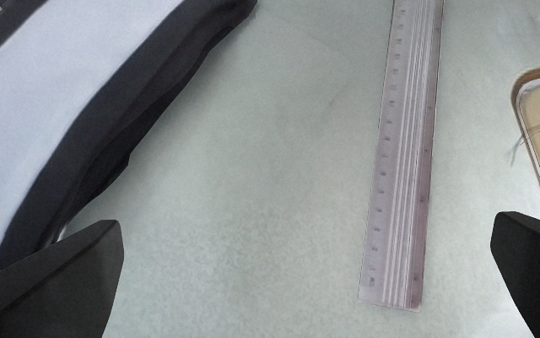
Find the real distance, not the image one, between the spot at [105, 122] and the ruler at [407, 180]. Answer in inches.
Just about 6.1 in.

Kindly provide the distance between the spot at [60, 19] and the spot at [46, 106]. Answer in inches.
The distance is about 2.1 in.

closer to camera: the spot at [418, 140] or the spot at [70, 326]?
The spot at [70, 326], it seems.

How far into the scene is the ruler at [407, 180], counting from the camera? Answer in inches.
9.9 in, roughly.

Distance of the spot at [152, 84] from camera < 23 in? (yes/no)
Yes

Let me know whether the spot at [105, 122] is farther from the camera than 4.1 in. (yes/no)
Yes

Distance of the spot at [46, 106] from the lens? Answer in inches.
About 8.8 in.

Find the distance between the spot at [60, 19] and the camera. Answer in inches.
I'd say 9.7 in.

